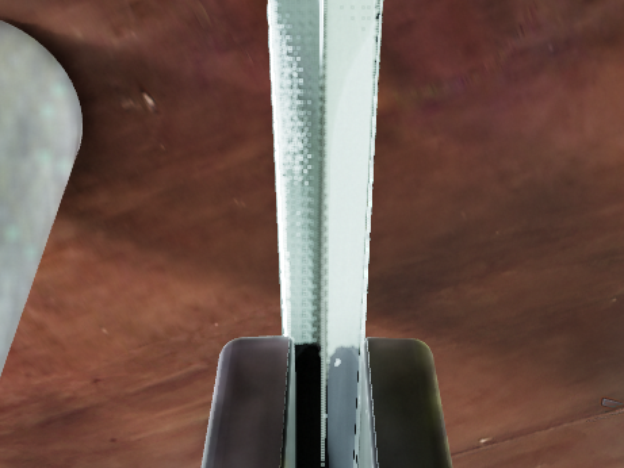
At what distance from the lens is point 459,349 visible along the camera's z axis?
406mm

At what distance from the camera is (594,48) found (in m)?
0.334

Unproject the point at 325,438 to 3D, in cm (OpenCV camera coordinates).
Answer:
(0.1, 2.0, 10.7)

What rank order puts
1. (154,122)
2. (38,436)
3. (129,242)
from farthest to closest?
(38,436) → (129,242) → (154,122)

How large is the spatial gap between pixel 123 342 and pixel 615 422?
191mm

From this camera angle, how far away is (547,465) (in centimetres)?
43.9

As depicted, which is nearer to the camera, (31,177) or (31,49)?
(31,177)

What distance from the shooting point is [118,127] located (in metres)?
0.360

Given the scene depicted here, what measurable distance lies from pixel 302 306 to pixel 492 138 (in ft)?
0.832

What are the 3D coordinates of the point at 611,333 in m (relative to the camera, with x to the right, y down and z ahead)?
(0.108, 0.036, 0.397)

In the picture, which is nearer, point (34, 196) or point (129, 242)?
point (34, 196)

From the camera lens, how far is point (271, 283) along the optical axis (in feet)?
1.291

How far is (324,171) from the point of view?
0.113 meters

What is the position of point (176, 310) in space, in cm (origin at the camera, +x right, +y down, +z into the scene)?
(-5.0, 2.8, 40.3)

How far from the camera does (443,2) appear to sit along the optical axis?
0.328 m

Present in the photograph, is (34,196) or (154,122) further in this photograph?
(154,122)

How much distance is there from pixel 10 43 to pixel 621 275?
216 mm

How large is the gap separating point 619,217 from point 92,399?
21.2 cm

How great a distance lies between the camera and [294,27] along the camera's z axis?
117 mm

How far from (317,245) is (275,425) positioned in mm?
24

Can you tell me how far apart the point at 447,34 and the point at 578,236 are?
0.288 ft

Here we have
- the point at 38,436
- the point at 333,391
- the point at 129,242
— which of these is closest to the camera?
the point at 333,391

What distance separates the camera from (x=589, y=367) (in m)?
0.407
